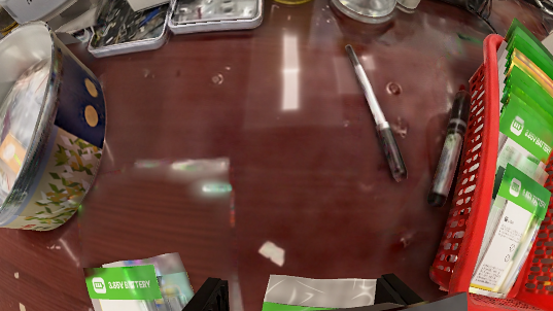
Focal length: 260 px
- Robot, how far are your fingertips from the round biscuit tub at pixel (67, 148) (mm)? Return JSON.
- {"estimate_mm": 203}
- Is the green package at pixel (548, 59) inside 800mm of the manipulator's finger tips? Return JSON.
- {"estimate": true}
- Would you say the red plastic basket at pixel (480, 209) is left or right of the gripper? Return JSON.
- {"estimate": "right"}
